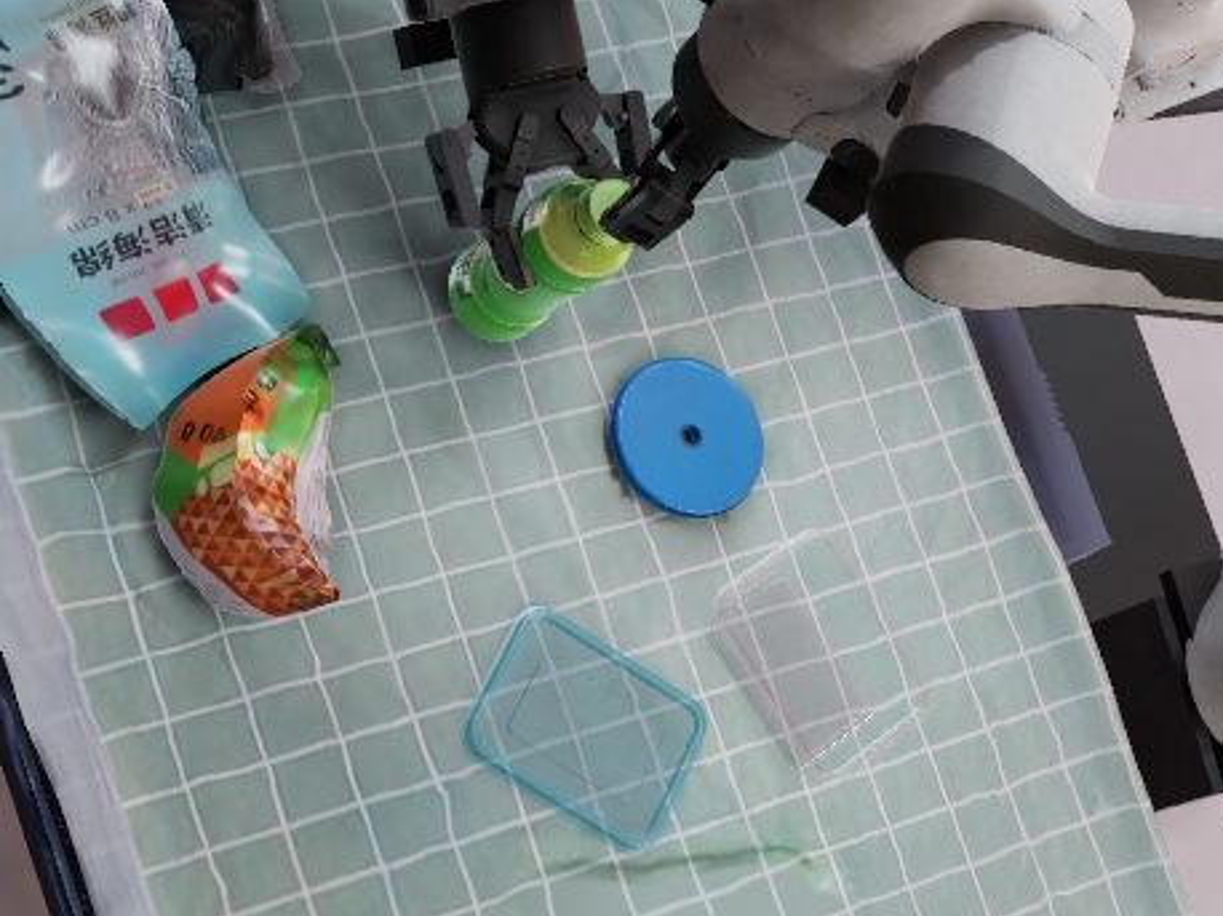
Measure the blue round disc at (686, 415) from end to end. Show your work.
Actual span ≈ 10.8 cm
Edges: (686, 358), (686, 518)
Span in pixels = 518 - 358 = 160 px
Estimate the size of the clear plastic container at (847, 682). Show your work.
Actual span ≈ 14.2 cm
Edges: (754, 563), (879, 755)
Span in pixels = sqrt((879 - 754)^2 + (755 - 563)^2) = 229 px
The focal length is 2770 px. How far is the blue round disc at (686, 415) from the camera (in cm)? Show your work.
Distance from the camera = focal length * actual span / span in pixels = 2770 * 10.8 / 160 = 187.0 cm
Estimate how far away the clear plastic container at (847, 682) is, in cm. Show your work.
Distance from the camera = focal length * actual span / span in pixels = 2770 * 14.2 / 229 = 171.8 cm
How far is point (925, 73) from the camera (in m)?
1.294
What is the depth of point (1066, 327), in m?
2.659
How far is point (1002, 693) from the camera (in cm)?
184.8
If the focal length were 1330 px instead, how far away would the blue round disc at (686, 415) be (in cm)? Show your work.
Distance from the camera = focal length * actual span / span in pixels = 1330 * 10.8 / 160 = 89.8 cm
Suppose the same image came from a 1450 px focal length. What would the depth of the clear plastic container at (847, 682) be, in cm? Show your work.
Distance from the camera = focal length * actual span / span in pixels = 1450 * 14.2 / 229 = 89.9 cm
